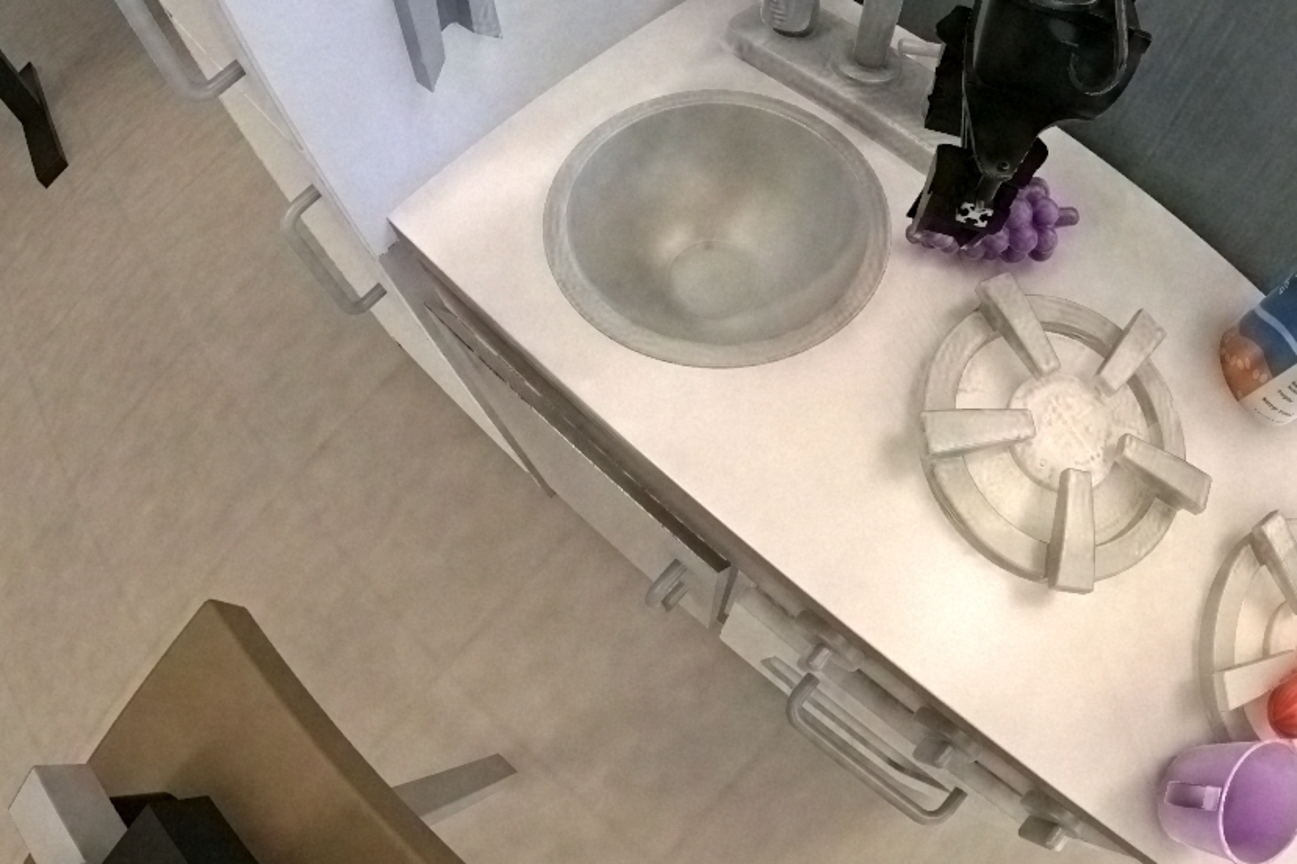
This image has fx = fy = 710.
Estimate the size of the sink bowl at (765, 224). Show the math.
Real size ≈ 16.1 cm
Opposite edges: (543, 229), (891, 229)
Size in pixels = 891 - 543 = 348 px
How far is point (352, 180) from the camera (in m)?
0.27
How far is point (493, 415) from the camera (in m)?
0.54
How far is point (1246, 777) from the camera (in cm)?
22.6
